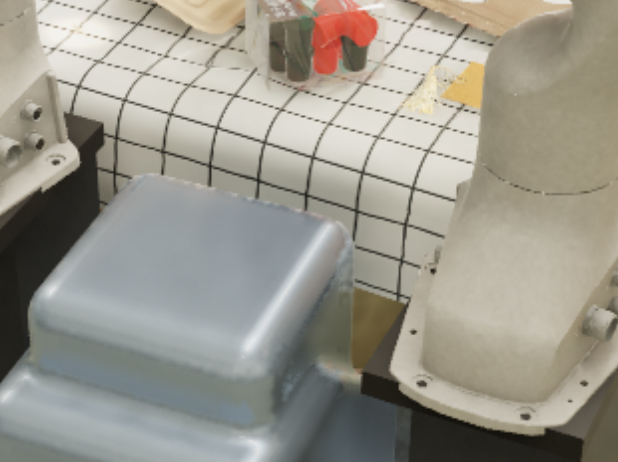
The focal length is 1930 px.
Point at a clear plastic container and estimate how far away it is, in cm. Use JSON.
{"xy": [309, 14], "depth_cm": 170.8}
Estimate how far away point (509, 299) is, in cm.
137.1
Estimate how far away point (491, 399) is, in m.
1.39
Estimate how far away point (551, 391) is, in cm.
138.8
